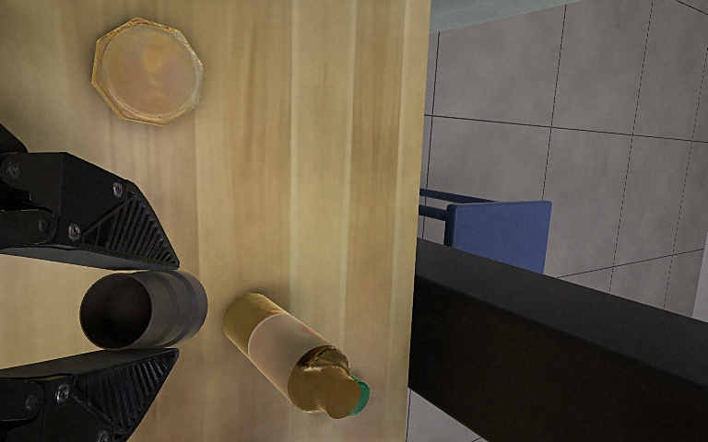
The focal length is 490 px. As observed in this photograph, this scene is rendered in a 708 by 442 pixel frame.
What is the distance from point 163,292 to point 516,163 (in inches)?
66.83

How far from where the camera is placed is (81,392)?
5.10 inches

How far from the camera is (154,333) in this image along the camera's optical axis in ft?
0.563

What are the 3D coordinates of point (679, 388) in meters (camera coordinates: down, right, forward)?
(0.122, 0.238, 0.355)

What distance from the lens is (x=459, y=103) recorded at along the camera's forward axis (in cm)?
152.2

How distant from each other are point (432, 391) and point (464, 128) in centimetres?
113.1

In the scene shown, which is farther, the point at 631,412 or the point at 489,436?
the point at 489,436

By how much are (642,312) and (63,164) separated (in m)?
0.537

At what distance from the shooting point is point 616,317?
1.577 feet

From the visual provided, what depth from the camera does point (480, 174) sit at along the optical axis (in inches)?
64.27

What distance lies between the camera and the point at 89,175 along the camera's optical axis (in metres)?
0.133

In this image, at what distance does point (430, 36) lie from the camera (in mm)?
1411

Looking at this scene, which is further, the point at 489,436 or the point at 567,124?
the point at 567,124

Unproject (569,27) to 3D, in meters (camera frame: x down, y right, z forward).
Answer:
(-0.705, 0.781, 1.764)

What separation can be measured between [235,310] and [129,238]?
242 millimetres

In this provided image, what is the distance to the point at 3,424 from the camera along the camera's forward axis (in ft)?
0.351

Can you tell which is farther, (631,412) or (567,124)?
(567,124)
